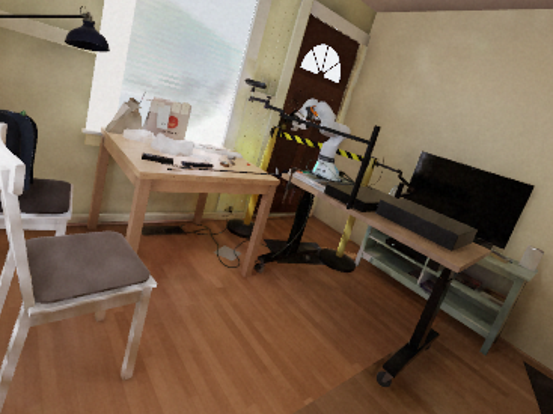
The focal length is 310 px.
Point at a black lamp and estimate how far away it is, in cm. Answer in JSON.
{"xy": [77, 38], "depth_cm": 167.0}
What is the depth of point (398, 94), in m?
3.19
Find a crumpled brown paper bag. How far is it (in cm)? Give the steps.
Position in the image: (125, 118)
Endpoints: (123, 100), (123, 129)
Size in pixels = 129 − 100 = 29 px
Actual size ≈ 18.5 cm
Distance = focal length × actual size / size in pixels = 310 × 18.5 / 29 = 197.8 cm
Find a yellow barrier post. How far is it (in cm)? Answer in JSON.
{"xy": [238, 223], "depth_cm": 293.3}
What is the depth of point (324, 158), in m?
2.24
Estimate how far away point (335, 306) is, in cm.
221.6
